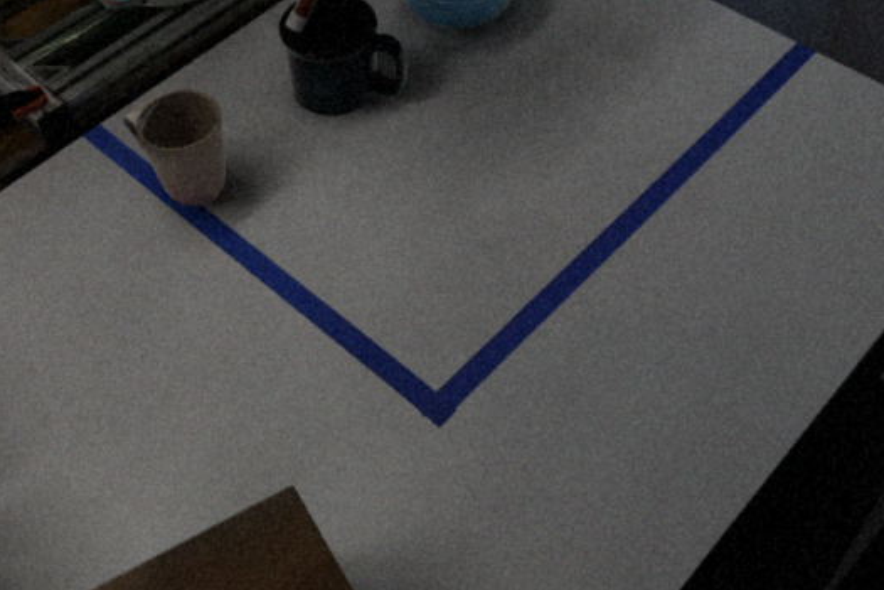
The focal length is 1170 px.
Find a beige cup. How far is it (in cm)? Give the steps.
Position in the image: (197, 172)
Edges: (160, 96), (219, 192)
Size in pixels = √((219 − 160)² + (192 − 96)²) = 113 px
True size ≈ 11.3 cm
Distance from the camera = focal length × true size ÷ size in pixels = 1170 × 11.3 ÷ 113 = 117.0 cm
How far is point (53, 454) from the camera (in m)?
1.015
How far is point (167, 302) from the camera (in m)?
1.117
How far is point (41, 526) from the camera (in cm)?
97.2
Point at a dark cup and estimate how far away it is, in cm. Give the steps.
Position in the image: (349, 53)
Edges: (288, 68), (388, 35)
Size in pixels = √((388 − 288)² + (68 − 35)²) = 105 px
True size ≈ 11.4 cm
Distance from the camera = focal length × true size ÷ size in pixels = 1170 × 11.4 ÷ 105 = 127.0 cm
